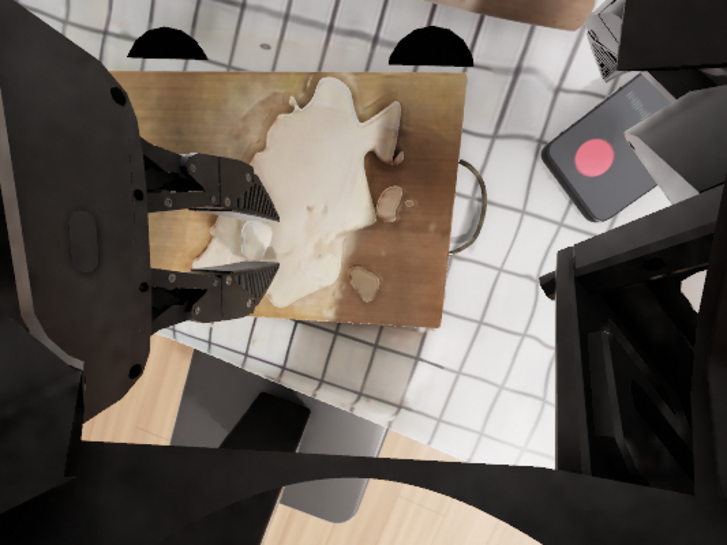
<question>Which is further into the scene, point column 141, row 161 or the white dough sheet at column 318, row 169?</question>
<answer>white dough sheet at column 318, row 169</answer>
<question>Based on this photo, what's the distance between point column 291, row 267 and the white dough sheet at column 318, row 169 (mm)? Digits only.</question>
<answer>80</answer>
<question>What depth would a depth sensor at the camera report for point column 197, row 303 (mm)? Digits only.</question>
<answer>110</answer>
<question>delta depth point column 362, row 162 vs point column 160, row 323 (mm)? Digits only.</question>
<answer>103</answer>
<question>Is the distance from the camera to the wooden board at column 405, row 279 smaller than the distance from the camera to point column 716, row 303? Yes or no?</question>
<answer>no</answer>
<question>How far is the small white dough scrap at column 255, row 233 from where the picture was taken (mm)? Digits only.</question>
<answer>194</answer>
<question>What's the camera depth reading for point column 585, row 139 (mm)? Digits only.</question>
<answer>197</answer>
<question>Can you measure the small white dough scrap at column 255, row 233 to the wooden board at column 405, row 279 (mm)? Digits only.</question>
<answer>123</answer>
